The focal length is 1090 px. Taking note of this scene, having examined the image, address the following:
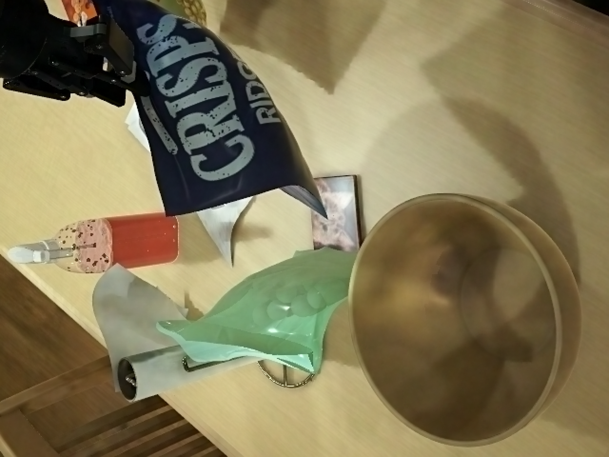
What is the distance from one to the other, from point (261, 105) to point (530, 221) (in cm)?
30.0

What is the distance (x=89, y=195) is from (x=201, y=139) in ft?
2.476

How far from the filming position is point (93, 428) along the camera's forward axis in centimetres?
178.3

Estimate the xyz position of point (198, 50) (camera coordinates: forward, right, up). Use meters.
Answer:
(0.987, -0.096, 0.161)

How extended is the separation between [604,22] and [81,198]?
890mm

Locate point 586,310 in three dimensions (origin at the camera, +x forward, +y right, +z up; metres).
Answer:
(1.158, 0.299, -0.087)

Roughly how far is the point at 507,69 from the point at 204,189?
406 millimetres

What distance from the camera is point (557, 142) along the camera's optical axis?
1164 millimetres

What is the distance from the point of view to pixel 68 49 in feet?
2.931

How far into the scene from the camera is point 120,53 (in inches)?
35.57

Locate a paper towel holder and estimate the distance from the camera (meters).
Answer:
[299,384], 1.427 meters

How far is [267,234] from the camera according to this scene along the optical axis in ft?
4.752

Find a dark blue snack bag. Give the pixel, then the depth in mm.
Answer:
(214,94), 977 mm

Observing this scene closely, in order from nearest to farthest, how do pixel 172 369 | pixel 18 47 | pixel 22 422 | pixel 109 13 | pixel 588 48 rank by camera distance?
pixel 18 47, pixel 109 13, pixel 588 48, pixel 172 369, pixel 22 422

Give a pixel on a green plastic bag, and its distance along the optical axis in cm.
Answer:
(277, 318), 120.3 cm

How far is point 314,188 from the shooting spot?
107.1 centimetres

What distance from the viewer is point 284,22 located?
1.399 metres

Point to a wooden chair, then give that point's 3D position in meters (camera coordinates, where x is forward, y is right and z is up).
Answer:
[59, 388], at (1.826, -0.410, -0.268)

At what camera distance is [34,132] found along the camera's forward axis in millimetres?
1763

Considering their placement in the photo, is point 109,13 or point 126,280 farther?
point 126,280

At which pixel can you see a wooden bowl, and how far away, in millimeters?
(434,292), 1257 millimeters

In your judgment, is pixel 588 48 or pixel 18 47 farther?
pixel 588 48
